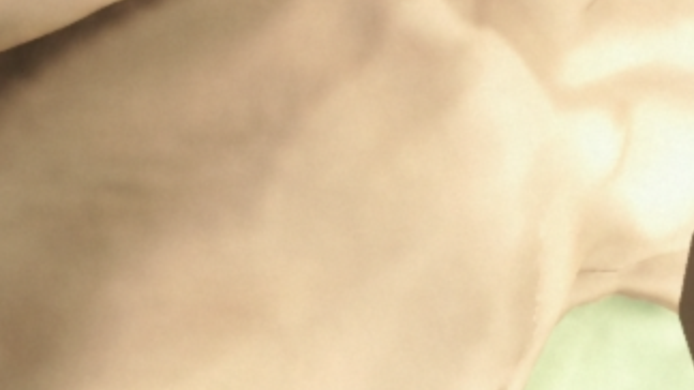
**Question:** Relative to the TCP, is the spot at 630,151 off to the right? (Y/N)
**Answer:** Y

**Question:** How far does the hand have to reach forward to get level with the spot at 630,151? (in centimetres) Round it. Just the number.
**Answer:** 7

